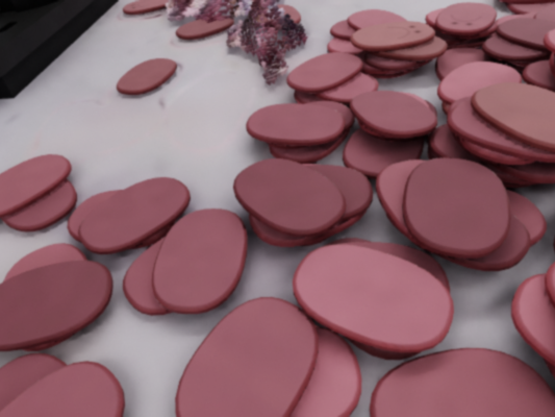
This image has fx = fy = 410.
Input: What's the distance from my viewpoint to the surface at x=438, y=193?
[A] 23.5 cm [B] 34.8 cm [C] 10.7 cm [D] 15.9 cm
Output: C
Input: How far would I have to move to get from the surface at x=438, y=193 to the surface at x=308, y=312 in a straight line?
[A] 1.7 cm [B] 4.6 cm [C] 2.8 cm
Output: B
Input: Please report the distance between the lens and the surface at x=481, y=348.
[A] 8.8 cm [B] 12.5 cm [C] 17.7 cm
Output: A
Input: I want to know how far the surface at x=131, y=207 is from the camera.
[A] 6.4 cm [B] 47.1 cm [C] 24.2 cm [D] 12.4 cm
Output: D
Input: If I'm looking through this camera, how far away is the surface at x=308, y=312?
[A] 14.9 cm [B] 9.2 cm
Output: B
